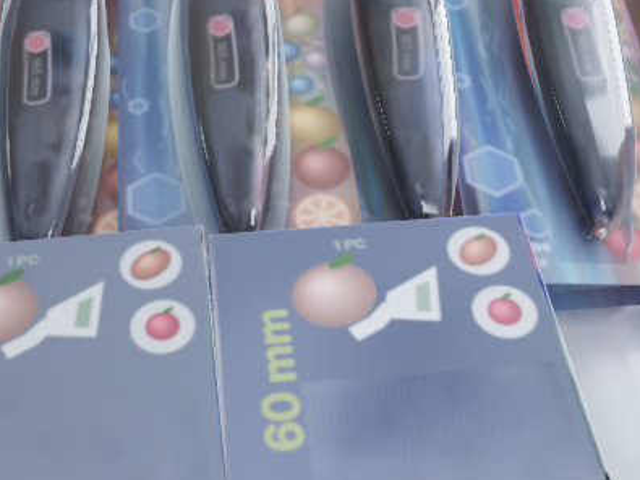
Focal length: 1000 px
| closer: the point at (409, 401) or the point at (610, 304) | The point at (409, 401) |
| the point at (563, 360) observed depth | 9.2 in |
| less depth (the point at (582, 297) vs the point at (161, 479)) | The point at (161, 479) |
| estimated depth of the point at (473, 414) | 8.8 in |
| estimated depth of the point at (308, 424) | 8.7 in |
